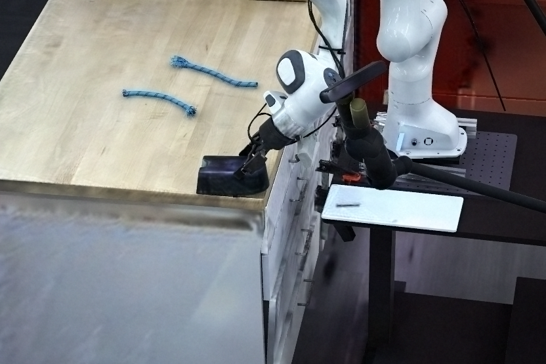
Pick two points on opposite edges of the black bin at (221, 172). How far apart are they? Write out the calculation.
Actual size ≈ 17.0 cm
Edge pixels: (198, 175), (268, 177)
Size in pixels = √((268 - 198)² + (177 - 175)²) = 70 px
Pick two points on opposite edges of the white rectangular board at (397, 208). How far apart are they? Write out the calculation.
Actual size ≈ 34.0 cm
Edge pixels: (325, 201), (459, 215)
Size in pixels = √((459 - 325)² + (215 - 201)²) = 135 px
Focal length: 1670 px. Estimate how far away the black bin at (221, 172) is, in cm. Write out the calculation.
Depth = focal length × actual size / size in pixels = 1670 × 17.0 / 70 = 405.6 cm
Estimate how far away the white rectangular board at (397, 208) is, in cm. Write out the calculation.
Depth = focal length × actual size / size in pixels = 1670 × 34.0 / 135 = 420.6 cm
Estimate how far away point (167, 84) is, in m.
4.513
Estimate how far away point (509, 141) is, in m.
4.429
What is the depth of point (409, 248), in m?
5.282
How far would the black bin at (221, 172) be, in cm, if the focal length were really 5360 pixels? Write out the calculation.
Depth = focal length × actual size / size in pixels = 5360 × 17.0 / 70 = 1301.7 cm
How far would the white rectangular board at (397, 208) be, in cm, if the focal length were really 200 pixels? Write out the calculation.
Depth = focal length × actual size / size in pixels = 200 × 34.0 / 135 = 50.4 cm
